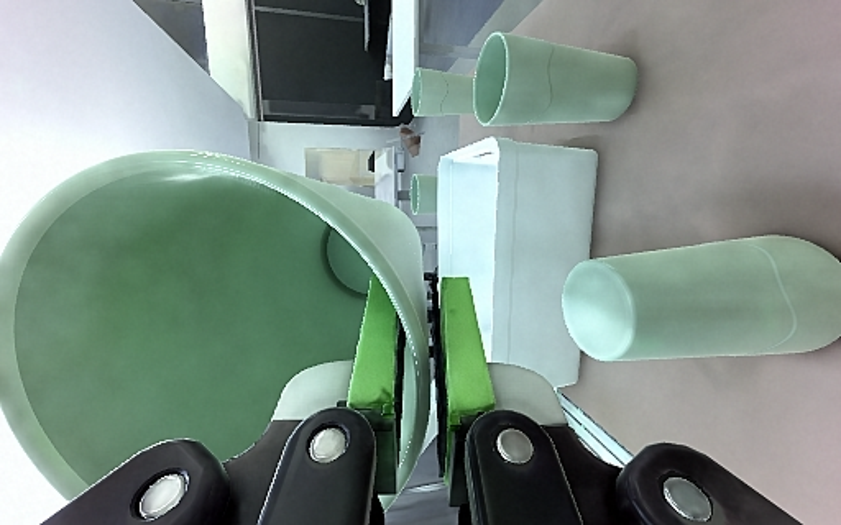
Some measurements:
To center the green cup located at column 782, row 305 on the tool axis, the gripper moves 9 in right and 3 in down.
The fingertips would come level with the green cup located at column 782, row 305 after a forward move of 4 in.
